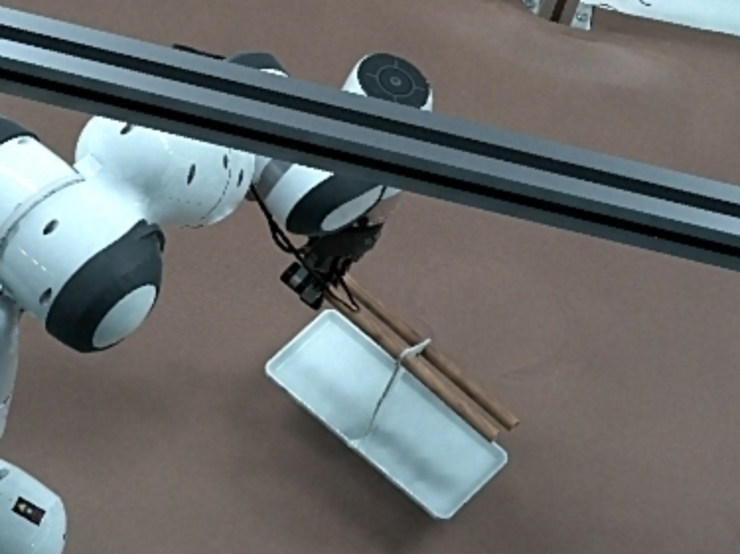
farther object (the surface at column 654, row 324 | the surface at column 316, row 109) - the surface at column 654, row 324
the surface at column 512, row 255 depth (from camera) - 3.93 m
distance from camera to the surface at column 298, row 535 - 3.69 m
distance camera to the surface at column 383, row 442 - 3.70 m
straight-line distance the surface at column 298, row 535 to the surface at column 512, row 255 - 0.43 m
